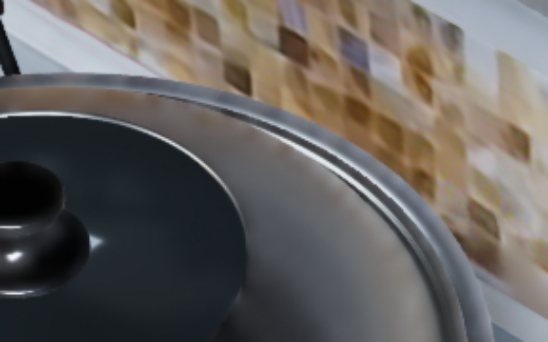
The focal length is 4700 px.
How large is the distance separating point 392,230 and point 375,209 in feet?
0.054

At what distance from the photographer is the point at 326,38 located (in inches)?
86.58

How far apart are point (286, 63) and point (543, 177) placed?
165mm

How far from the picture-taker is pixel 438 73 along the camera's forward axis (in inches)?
84.55

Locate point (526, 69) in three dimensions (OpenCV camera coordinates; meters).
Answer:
(0.112, -0.045, 2.097)

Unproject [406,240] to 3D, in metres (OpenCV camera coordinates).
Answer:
(0.058, 0.030, 2.053)

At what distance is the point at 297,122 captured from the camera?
2.118 m

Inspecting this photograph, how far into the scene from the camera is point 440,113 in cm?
216.3

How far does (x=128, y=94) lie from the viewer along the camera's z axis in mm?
2074

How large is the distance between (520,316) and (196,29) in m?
0.221

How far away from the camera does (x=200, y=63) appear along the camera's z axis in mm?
2289

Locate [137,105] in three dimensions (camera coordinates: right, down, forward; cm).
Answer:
(-5.9, -2.9, 205.2)

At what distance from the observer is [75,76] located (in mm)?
2150

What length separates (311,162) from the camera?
2.053 m

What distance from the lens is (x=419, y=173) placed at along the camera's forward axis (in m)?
2.201
